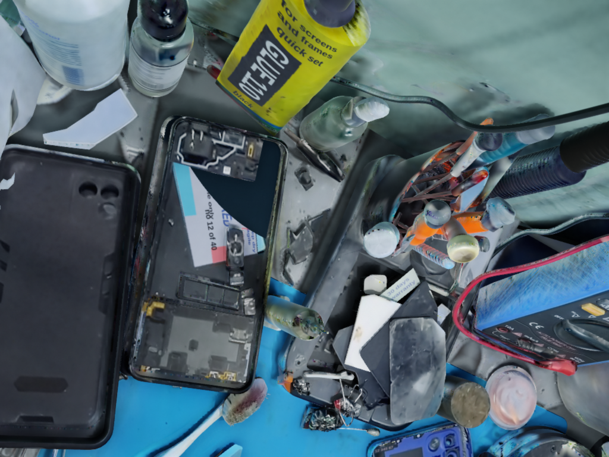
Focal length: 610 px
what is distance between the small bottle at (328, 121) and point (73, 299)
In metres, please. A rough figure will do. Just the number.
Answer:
0.19
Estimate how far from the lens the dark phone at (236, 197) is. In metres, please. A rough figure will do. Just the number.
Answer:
0.39
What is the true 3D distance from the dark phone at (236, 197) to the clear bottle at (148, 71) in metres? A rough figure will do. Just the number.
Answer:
0.10
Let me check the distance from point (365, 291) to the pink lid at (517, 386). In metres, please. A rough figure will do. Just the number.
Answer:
0.15
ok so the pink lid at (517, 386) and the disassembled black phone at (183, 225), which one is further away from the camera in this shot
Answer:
pink lid
